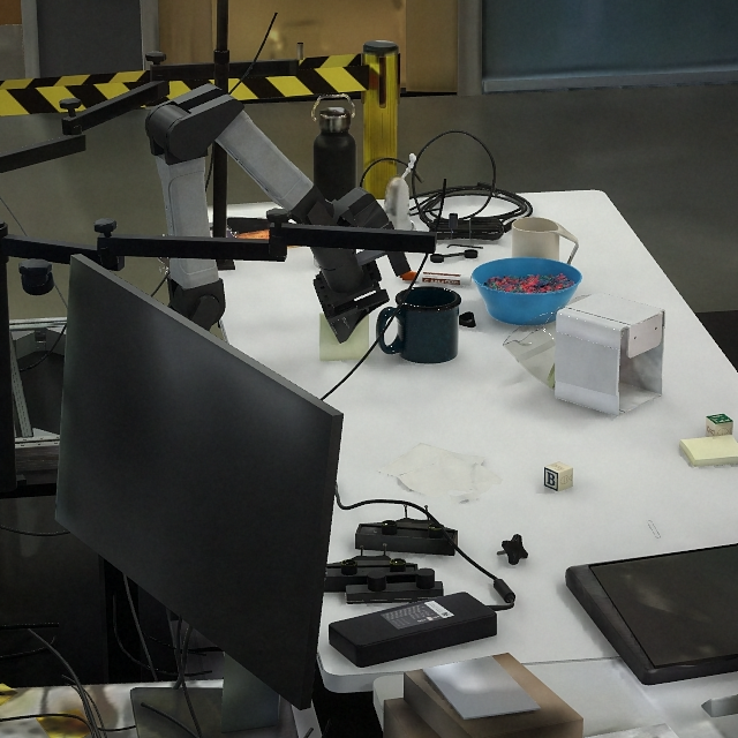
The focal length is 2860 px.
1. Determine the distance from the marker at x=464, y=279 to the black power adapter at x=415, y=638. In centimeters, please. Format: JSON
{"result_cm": 134}
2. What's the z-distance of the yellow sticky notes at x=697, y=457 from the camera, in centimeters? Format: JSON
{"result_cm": 406}
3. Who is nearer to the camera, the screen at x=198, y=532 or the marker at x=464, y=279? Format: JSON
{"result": "screen"}
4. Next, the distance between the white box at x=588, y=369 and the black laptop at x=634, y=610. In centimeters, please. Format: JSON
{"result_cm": 74}
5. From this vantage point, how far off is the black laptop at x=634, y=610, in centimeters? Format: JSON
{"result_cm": 356}
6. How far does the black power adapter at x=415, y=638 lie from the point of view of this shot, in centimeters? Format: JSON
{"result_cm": 350}
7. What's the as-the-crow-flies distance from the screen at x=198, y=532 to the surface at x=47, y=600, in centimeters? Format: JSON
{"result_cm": 234}
